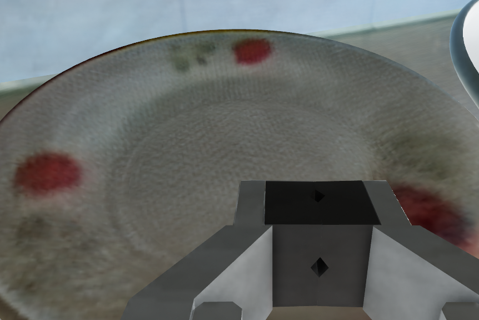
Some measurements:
**Question:** Could you tell me how far to the left or right pixel column 103, row 195 is from the fingers? No need to be exact.
**Answer:** Left: 0.08 m.

**Question:** I need the approach-axis distance from the fingertips to pixel column 103, row 195. No need to be exact.
**Answer:** Approximately 0.06 m.

**Question:** How far is it from the fingertips to pixel column 315, row 66? No need to be exact.
**Answer:** Approximately 0.15 m.

**Question:** How far forward must the end effector still travel before its fingertips draw level with pixel column 275, row 86? No need to be exact.
**Answer:** Approximately 0.15 m.

